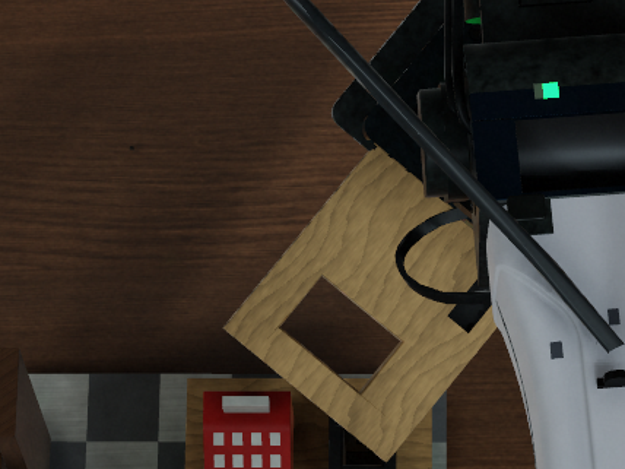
**Camera-to-point at (165, 271) range? Measure in metres. A rough figure will do.**
1.4 meters

**Does the point at (205, 271) fall at a range of less than 0.6 meters from the camera?**
no

**Of the point at (497, 103) and the point at (345, 197), which has the smaller depth?**
the point at (497, 103)

**Depth of the point at (605, 24) from the viewer? Measure in metres. A rough figure will do.**
1.0 meters

